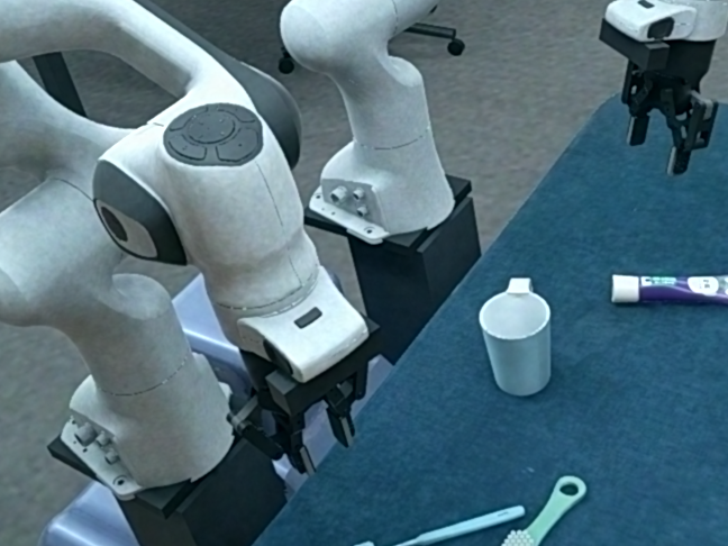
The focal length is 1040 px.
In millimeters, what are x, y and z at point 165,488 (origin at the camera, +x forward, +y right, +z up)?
(1215, -225, -244)

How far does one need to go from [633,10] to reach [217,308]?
1.899 ft

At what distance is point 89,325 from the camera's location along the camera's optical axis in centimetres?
105.9

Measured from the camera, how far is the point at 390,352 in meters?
1.695

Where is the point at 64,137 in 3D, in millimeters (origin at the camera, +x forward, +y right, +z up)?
(1022, -292, 132)

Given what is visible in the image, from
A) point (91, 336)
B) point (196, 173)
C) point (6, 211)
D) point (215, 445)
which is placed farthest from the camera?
point (215, 445)

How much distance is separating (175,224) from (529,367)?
57.4cm

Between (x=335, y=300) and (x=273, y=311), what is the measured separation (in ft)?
0.152

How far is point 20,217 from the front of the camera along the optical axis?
0.995m

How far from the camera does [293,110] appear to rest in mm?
838

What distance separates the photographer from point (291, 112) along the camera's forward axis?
0.832 m

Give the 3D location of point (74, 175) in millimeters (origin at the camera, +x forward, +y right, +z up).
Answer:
(1031, -284, 96)

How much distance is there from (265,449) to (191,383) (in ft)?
1.103

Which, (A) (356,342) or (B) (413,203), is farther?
(B) (413,203)

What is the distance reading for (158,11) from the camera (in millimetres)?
852

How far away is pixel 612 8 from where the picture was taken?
1.098m

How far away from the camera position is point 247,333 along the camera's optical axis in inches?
30.63

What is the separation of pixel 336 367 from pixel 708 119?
57.6cm

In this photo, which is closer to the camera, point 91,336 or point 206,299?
point 91,336

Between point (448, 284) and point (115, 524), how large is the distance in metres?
0.646

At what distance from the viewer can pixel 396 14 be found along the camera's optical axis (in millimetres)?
1311

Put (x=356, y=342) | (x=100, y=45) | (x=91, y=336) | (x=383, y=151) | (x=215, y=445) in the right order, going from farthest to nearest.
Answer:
(x=383, y=151)
(x=215, y=445)
(x=91, y=336)
(x=100, y=45)
(x=356, y=342)

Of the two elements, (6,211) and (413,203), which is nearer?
(6,211)
